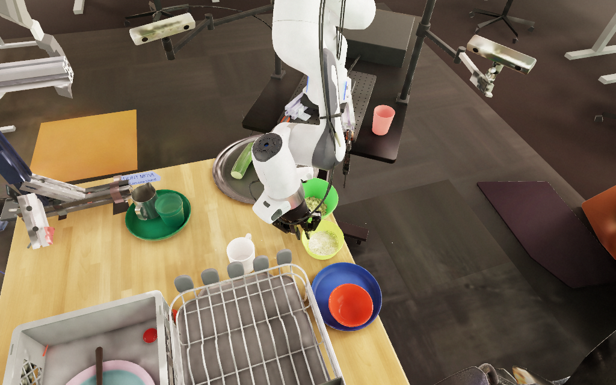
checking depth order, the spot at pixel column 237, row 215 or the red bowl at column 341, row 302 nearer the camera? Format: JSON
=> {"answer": "red bowl at column 341, row 302"}
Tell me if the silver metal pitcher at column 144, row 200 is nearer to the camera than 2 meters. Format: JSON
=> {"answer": true}
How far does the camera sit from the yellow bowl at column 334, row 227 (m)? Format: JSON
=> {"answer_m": 1.057}
